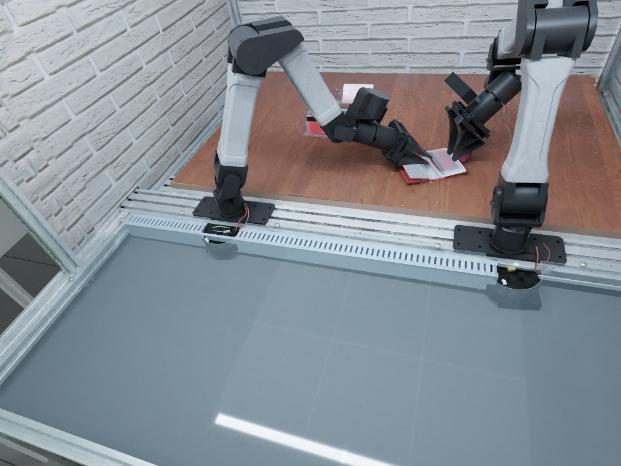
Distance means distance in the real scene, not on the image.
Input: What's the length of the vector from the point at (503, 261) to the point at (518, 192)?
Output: approx. 14.1 cm
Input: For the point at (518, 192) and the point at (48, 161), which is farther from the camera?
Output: the point at (48, 161)
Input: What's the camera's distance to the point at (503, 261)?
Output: approx. 73.0 cm
